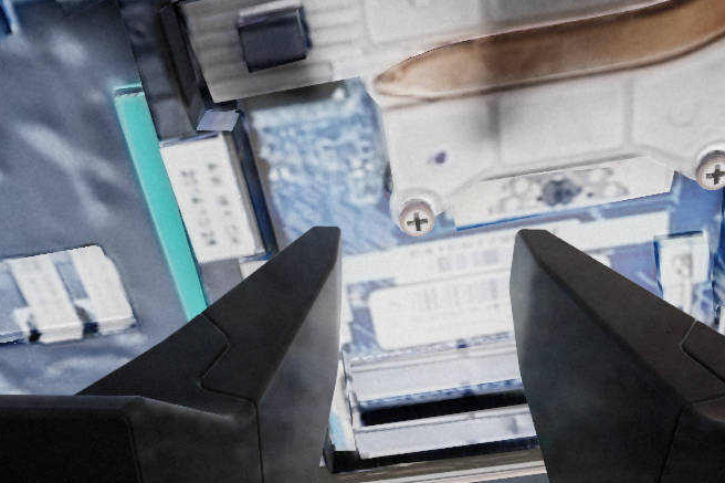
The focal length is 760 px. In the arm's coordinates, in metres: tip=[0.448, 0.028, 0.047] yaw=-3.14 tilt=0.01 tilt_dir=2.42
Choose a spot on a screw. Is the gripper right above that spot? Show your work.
Screw: pixel (414, 216)
Where the gripper would land: (418, 194)
Gap right in the image ≈ -0.001 m
Gap up in the image ≈ -0.004 m
Image right, in the arm's axes = (cos(yaw), sin(yaw)) = (cos(-3.14), sin(-3.14)) = (-1.000, -0.002)
Image up, in the arm's axes = (-sin(yaw), cos(yaw)) = (0.002, -1.000)
Move = gap right × image right + gap up × image up = -0.001 × (-1.000, -0.002) + (-0.004) × (0.002, -1.000) = (0.001, 0.004) m
Target = tip + move = (0.448, 0.028) + (0.001, 0.004) = (0.449, 0.032) m
Distance to move = √(0.001² + 0.004²) = 0.004 m
Lined up (within 0.02 m)? 0.004 < 0.02, so yes
